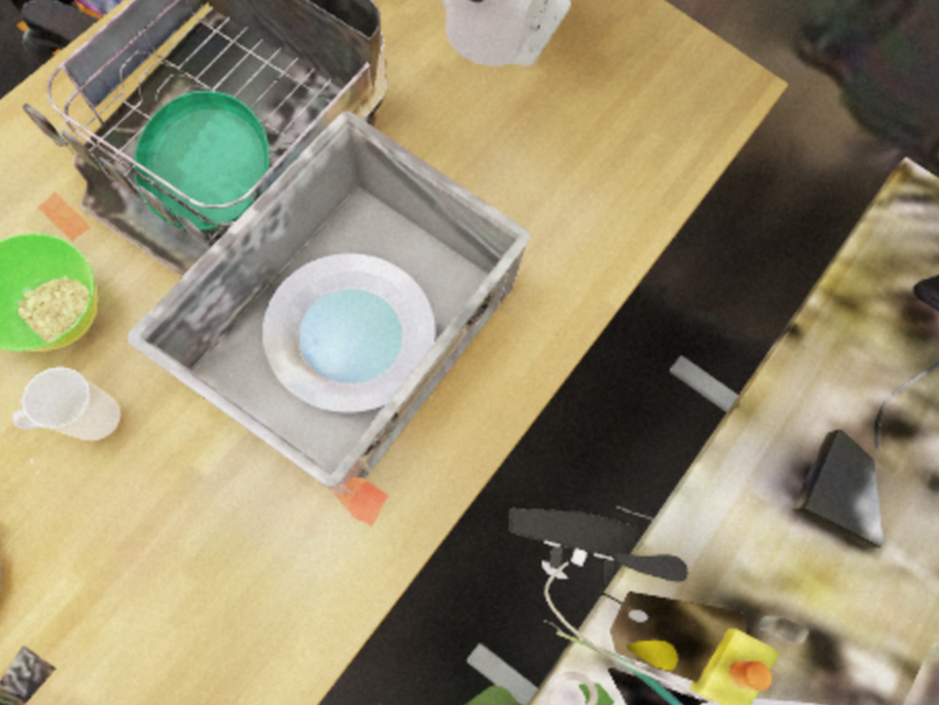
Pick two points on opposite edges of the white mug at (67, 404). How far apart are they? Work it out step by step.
True size ≈ 7.9 cm
Edge pixels: (63, 433), (74, 370)
Size in pixels = √((74 - 63)² + (433 - 370)²) = 64 px
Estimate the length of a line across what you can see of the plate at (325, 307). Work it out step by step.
True size ≈ 22.6 cm
Edge pixels: (293, 393), (395, 267)
Size in pixels = √((395 - 293)² + (393 - 267)²) = 162 px
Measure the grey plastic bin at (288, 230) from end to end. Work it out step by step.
True size ≈ 39.6 cm
Edge pixels: (235, 421), (432, 167)
Size in pixels = √((432 - 235)² + (421 - 167)²) = 321 px
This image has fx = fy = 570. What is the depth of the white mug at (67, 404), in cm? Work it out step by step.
Depth = focal length × true size / size in pixels = 570 × 7.9 / 64 = 70.4 cm
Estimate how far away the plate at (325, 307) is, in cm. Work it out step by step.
Depth = focal length × true size / size in pixels = 570 × 22.6 / 162 = 79.5 cm
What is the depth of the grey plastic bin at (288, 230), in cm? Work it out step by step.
Depth = focal length × true size / size in pixels = 570 × 39.6 / 321 = 70.3 cm
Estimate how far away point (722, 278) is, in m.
1.497
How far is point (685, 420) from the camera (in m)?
1.616
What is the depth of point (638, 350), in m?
1.657
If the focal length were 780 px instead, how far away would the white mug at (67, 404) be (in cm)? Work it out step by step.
Depth = focal length × true size / size in pixels = 780 × 7.9 / 64 = 96.3 cm
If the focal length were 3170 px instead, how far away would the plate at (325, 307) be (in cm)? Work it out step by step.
Depth = focal length × true size / size in pixels = 3170 × 22.6 / 162 = 442.2 cm
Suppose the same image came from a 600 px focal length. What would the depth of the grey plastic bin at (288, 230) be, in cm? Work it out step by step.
Depth = focal length × true size / size in pixels = 600 × 39.6 / 321 = 74.0 cm
